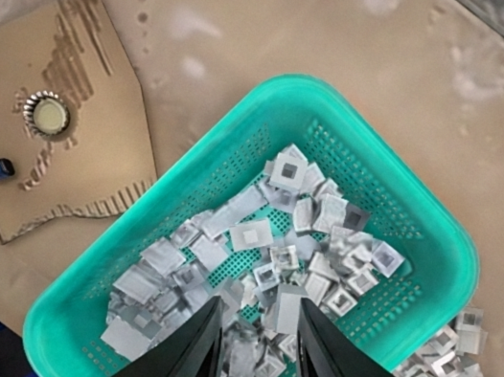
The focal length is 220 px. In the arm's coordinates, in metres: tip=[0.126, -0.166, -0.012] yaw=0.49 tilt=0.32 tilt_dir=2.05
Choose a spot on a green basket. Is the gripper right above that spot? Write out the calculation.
Green basket: at (429, 253)
Where the gripper would land: (260, 271)
Gap right in the picture ≈ 0.098 m
Gap up in the picture ≈ 0.017 m
Picture right, in the arm's axes = (cos(yaw), sin(yaw)) = (cos(0.49), sin(0.49)) = (0.882, 0.471)
Picture up, in the arm's axes = (-sin(yaw), cos(yaw)) = (-0.471, 0.882)
Move = gap right × picture right + gap up × picture up = 0.098 × (0.882, 0.471) + 0.017 × (-0.471, 0.882) = (0.078, 0.061) m
Goal = tip + move = (0.126, -0.166) + (0.078, 0.061) = (0.204, -0.105) m
Length of the move = √(0.078² + 0.061²) = 0.099 m
Lined up (within 0.02 m)? 0.099 ≥ 0.02, so no
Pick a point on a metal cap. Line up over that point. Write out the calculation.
Metal cap: at (42, 114)
Where the gripper would land: (260, 271)
Gap right in the picture ≈ -0.160 m
Gap up in the picture ≈ 0.110 m
Picture right, in the arm's axes = (cos(yaw), sin(yaw)) = (cos(0.49), sin(0.49)) = (0.882, 0.471)
Picture up, in the arm's axes = (-sin(yaw), cos(yaw)) = (-0.471, 0.882)
Move = gap right × picture right + gap up × picture up = -0.160 × (0.882, 0.471) + 0.110 × (-0.471, 0.882) = (-0.193, 0.022) m
Goal = tip + move = (0.126, -0.166) + (-0.193, 0.022) = (-0.067, -0.144) m
Length of the move = √((-0.193)² + 0.022²) = 0.194 m
Lined up before the move (within 0.02 m)? 0.194 ≥ 0.02, so no
